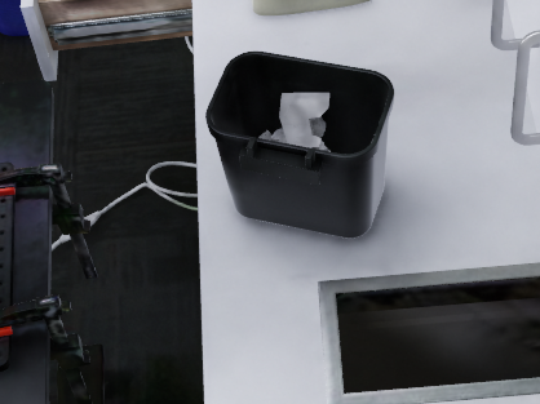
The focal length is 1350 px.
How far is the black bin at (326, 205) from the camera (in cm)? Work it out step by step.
Physical size ~ 20.2 cm
Opposite edges: (208, 128), (385, 158)
Size in pixels = sqrt((385 - 208)**2 + (158 - 128)**2) = 180 px
Depth = focal length * physical size / size in pixels = 1350 * 20.2 / 180 = 151.5 cm
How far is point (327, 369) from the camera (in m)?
1.45
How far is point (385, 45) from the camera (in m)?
1.72
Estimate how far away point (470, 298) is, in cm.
151.6
